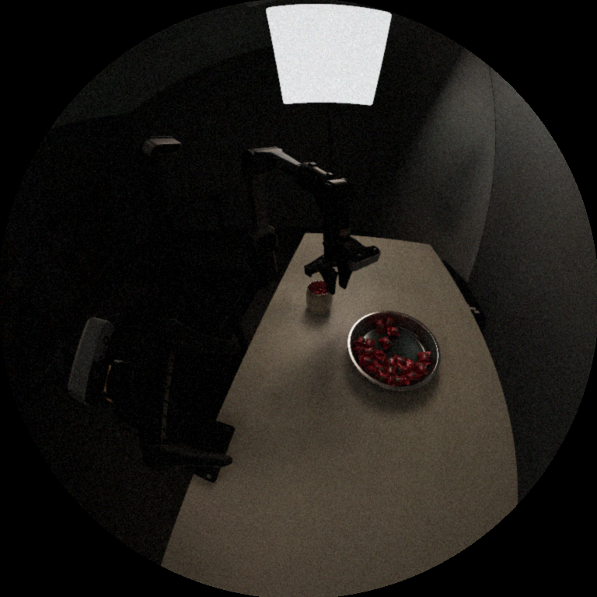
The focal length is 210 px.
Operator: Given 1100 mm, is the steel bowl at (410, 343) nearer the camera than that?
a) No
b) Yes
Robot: b)
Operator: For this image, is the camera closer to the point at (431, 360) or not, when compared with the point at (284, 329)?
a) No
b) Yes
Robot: b)
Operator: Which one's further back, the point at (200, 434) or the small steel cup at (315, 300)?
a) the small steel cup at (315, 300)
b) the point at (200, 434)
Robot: a)
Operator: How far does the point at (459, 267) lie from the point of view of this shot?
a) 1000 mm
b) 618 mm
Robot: a)
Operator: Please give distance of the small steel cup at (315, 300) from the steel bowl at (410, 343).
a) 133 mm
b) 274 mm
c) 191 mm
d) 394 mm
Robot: b)
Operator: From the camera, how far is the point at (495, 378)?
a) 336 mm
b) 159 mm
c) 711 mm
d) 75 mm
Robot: a)
